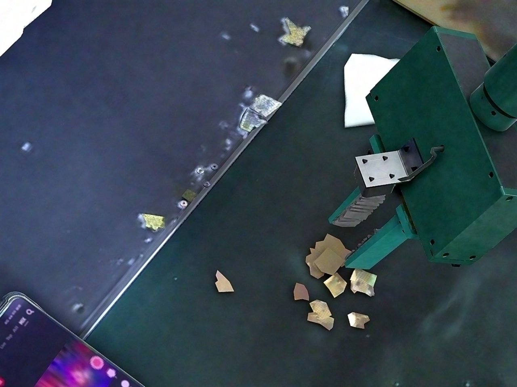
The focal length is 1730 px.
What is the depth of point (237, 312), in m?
1.324
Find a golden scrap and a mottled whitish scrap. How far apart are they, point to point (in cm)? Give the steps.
Golden scrap: at (335, 279), depth ≈ 135.9 cm
Mottled whitish scrap: at (267, 102), depth ≈ 141.5 cm
Gap in the image plane ≈ 15.2 cm
Depth gap = 141.5 − 135.9 = 5.6 cm
Distance = √(gap in the image plane² + depth gap²) = √(15.2² + 5.6²) = 16.2 cm
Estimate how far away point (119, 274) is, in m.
1.289
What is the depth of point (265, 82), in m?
1.432
